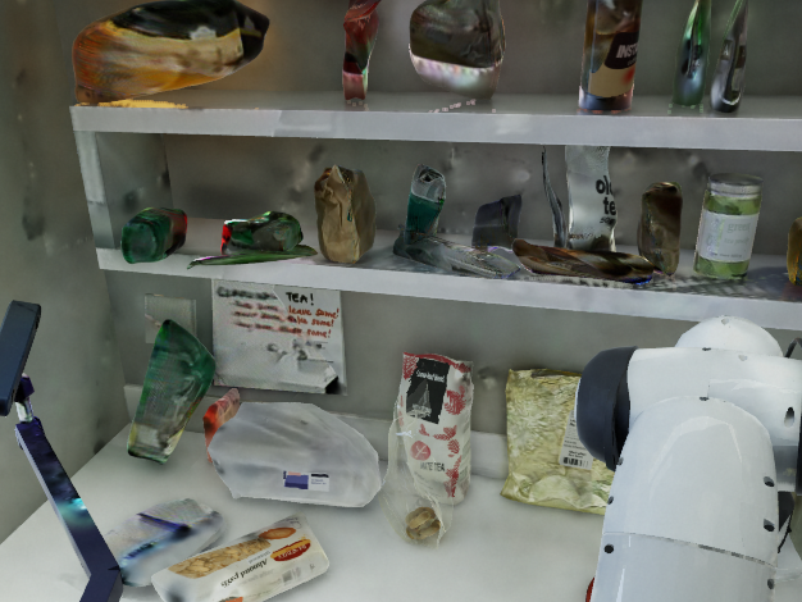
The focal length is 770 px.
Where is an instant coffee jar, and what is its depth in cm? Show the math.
Location: (619, 46)
Edges: (583, 48), (637, 52)
Size in pixels = √((637 - 583)² + (52 - 48)²) = 54 px
Physical size ≈ 7.0 cm
Distance from the camera = focal length · physical size / size in pixels = 770 · 7.0 / 54 = 99.8 cm
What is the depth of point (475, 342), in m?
1.420
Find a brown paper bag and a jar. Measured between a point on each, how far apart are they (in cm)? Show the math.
Brown paper bag: pixel (346, 233), depth ≈ 119.6 cm
Jar: pixel (724, 258), depth ≈ 109.2 cm
Offset across the image ≈ 54.2 cm
Depth offset = 119.6 - 109.2 = 10.4 cm
Straight-line distance = √(offset across the image² + depth offset²) = √(54.2² + 10.4²) = 55.2 cm
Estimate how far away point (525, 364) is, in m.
1.407
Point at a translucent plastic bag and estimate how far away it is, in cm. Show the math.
Location: (322, 471)
Edges: (208, 445), (377, 459)
Size in pixels = √((377 - 208)² + (459 - 445)²) = 170 px
Physical size ≈ 32.3 cm
Distance from the camera = focal length · physical size / size in pixels = 770 · 32.3 / 170 = 146.3 cm
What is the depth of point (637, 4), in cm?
97.7
